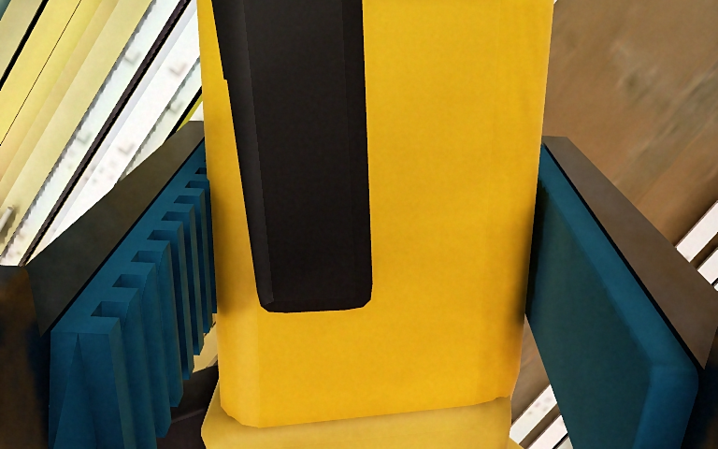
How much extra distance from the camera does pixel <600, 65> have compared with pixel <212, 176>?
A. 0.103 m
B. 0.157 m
A
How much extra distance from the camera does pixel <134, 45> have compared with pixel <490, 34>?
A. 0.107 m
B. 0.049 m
A
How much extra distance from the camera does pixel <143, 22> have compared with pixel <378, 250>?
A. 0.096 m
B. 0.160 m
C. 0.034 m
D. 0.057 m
A
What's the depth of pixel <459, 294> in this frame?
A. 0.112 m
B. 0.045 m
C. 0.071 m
C
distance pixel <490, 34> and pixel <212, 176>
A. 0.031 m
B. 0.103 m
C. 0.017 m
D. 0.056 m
A
